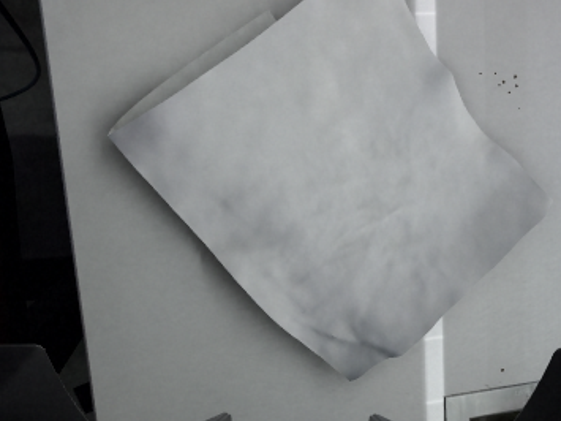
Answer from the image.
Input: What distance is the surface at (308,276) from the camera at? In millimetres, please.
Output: 244 mm.
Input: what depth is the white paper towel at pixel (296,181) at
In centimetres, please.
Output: 24.1 cm.
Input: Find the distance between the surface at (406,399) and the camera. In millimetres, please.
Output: 280 mm.
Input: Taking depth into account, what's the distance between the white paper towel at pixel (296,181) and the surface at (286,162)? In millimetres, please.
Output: 11 mm.
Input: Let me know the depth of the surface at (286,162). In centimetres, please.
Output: 23.9 cm.
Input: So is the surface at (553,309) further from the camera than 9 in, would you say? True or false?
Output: True.
